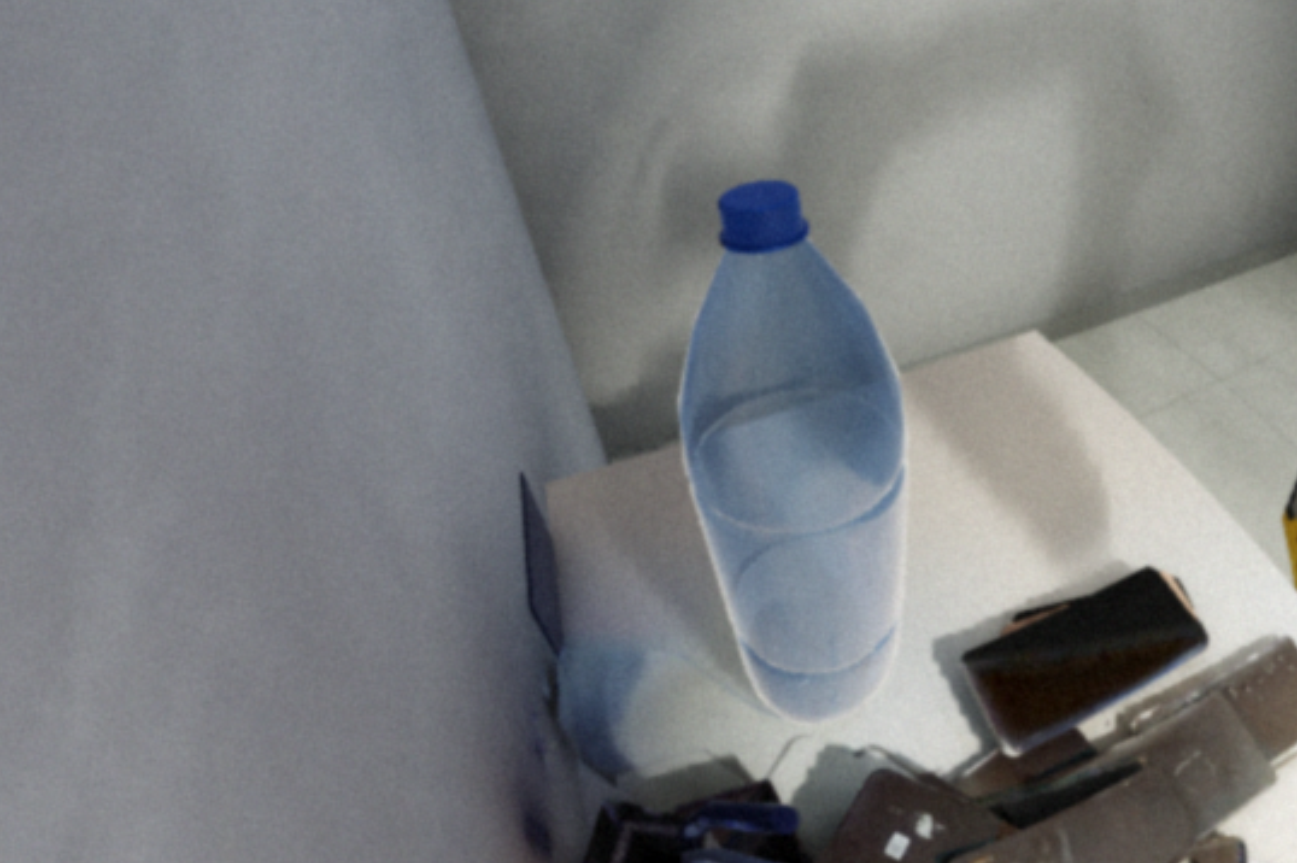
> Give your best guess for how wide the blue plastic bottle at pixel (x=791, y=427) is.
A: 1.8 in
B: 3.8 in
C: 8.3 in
B
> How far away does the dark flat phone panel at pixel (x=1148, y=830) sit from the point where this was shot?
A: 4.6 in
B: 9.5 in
B
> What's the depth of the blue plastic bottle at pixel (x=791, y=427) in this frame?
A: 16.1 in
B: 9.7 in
B
